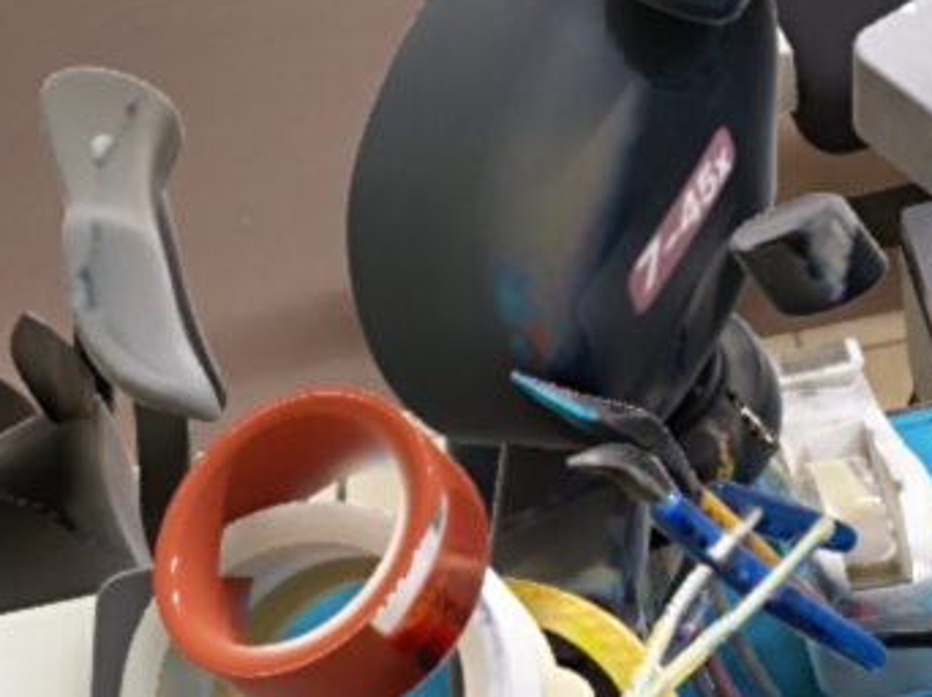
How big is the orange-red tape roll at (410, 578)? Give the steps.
Real size ~ 7.1 cm
Edge pixels: (227, 685), (419, 429)
Size in pixels = sqrt((419 - 227)**2 + (685 - 429)**2) = 320 px
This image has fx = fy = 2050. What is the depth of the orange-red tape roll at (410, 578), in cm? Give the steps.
Depth = focal length * real size / size in pixels = 2050 * 7.1 / 320 = 45.5 cm
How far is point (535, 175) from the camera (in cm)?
53.5
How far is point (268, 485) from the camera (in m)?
0.50
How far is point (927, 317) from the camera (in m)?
1.50
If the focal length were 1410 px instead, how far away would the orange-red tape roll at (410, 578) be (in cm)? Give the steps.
Depth = focal length * real size / size in pixels = 1410 * 7.1 / 320 = 31.3 cm
